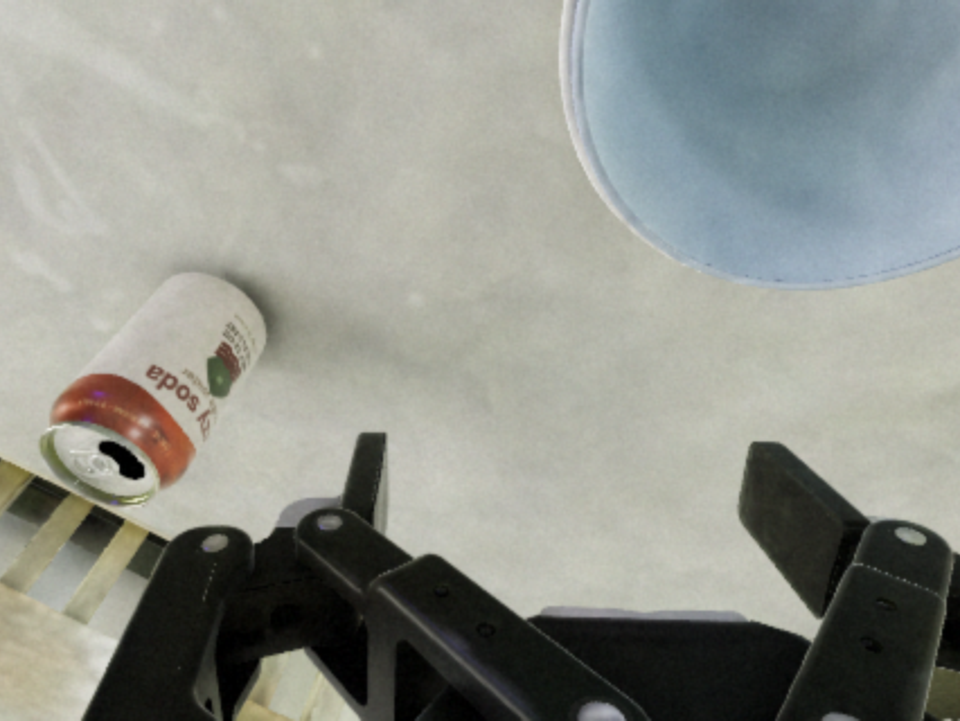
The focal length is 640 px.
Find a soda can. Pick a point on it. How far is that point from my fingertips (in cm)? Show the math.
Where the fingertips would meet: at (556, 444), depth ≈ 16.9 cm
Soda can: at (143, 451), depth ≈ 27.4 cm
Forward = object depth - fingertip depth = 27.4 - 16.9 = 10.5 cm
Right of the fingertips ≈ -15.5 cm
Down from the fingertips ≈ 1.7 cm
Distance = √(forward² + right² + down²) = √(10.5² + (-15.5)² + 1.7²) = 18.8 cm
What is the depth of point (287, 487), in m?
0.471
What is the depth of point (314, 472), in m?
0.453
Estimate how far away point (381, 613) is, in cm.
9.1
